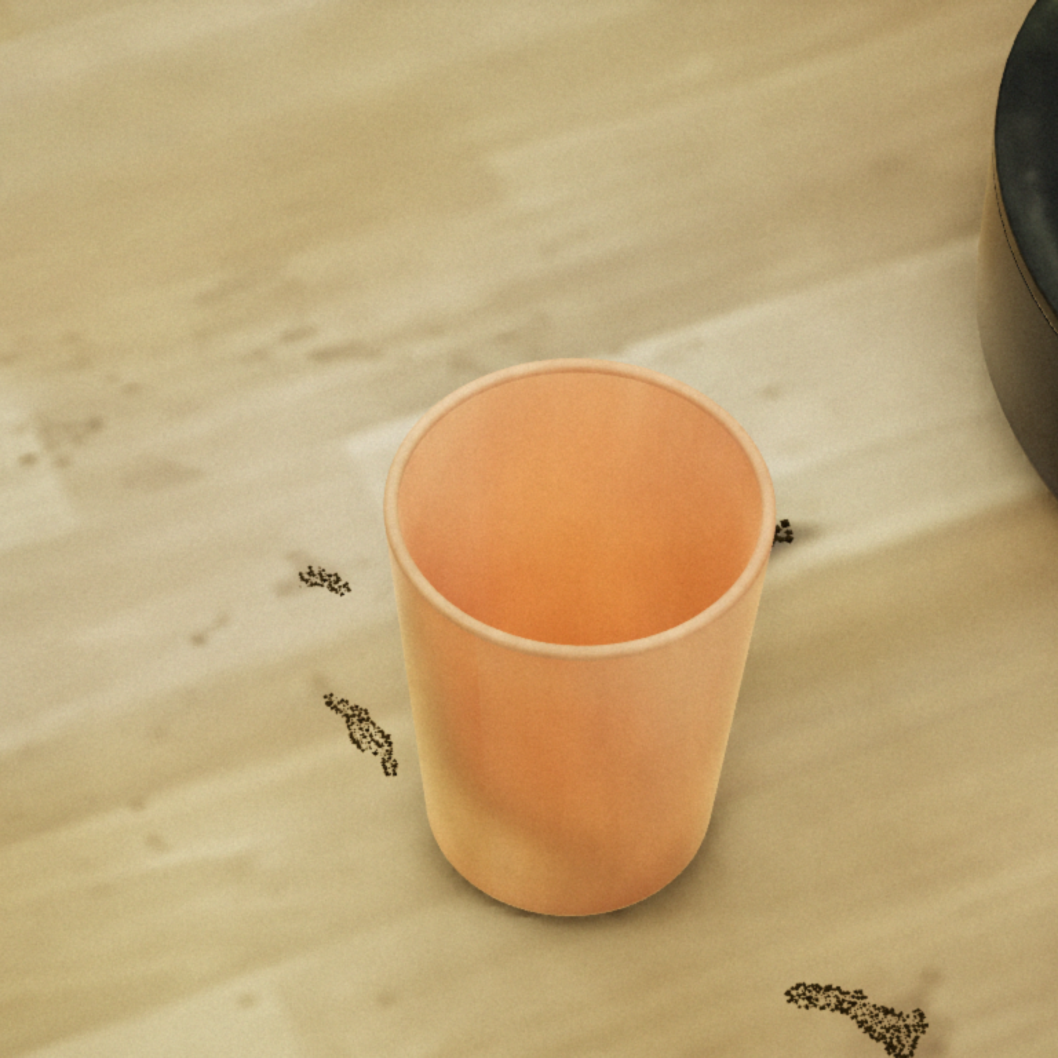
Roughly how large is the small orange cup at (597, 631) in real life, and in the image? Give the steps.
Physical size ≈ 6.2 cm
Endpoints: (557, 359), (637, 902)
Apparent size = √((637 - 557)² + (902 - 359)²) = 549 px
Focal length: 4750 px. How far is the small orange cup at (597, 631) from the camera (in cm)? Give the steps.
Depth = focal length × physical size / apparent size = 4750 × 6.2 / 549 = 53.6 cm
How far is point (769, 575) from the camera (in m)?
0.561
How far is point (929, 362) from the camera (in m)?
0.584
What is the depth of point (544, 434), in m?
0.515
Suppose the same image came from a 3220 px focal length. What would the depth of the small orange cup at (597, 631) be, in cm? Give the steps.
Depth = focal length × physical size / apparent size = 3220 × 6.2 / 549 = 36.4 cm
